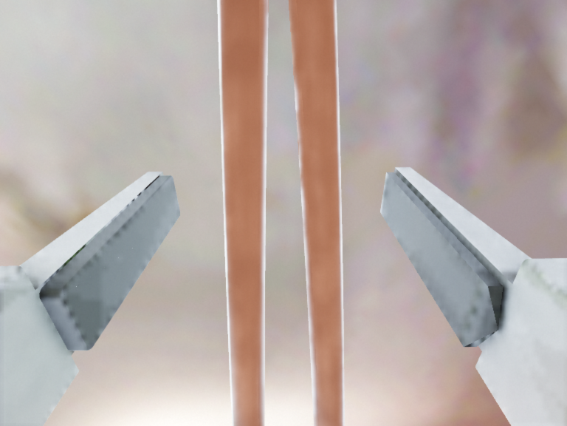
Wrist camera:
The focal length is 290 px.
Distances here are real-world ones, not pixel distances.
1. Distance of the spot at (57, 333) relative to the spot at (566, 424)?
64 millimetres
2. Find the real distance, not the image one, between the spot at (385, 209) and the spot at (233, 103).
47 millimetres
3. How distant is the spot at (259, 168) from the spot at (422, 245)?
41 millimetres
4. Which of the two, the spot at (566, 424) or the spot at (385, 209), is further from the camera?
the spot at (385, 209)
5. Report the depth value at the spot at (233, 103).
68 millimetres
6. The spot at (57, 333) and the spot at (259, 168): which of them is farther from the lens?
the spot at (259, 168)
7. Guess how far the spot at (172, 183) is from the lens.
78 millimetres
